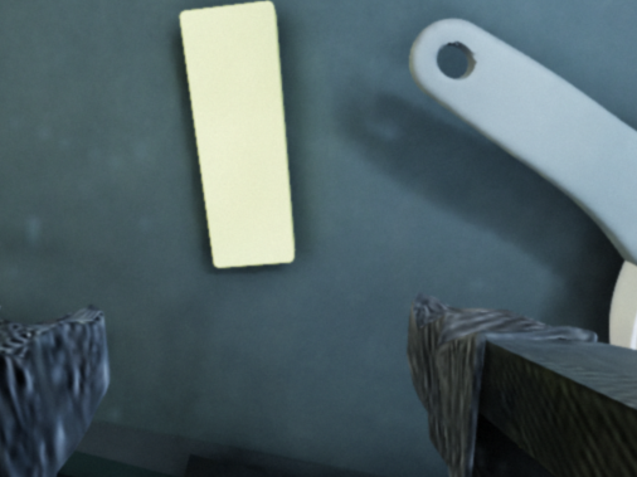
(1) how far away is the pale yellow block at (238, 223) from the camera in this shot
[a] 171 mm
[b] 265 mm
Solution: [a] 171 mm
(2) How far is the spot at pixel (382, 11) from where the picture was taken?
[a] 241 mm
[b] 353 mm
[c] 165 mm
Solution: [c] 165 mm
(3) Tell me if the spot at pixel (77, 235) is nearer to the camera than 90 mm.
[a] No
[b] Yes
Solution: [a] No
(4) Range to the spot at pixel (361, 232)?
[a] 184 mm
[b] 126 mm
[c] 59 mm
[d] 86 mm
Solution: [a] 184 mm
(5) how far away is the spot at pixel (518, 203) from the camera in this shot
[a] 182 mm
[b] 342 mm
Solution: [a] 182 mm
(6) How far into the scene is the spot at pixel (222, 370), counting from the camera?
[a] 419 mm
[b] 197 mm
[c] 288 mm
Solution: [b] 197 mm
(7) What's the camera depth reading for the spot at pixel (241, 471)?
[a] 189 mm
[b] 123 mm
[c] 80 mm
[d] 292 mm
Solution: [a] 189 mm
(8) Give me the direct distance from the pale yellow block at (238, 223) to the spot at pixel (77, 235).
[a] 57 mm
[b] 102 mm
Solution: [a] 57 mm
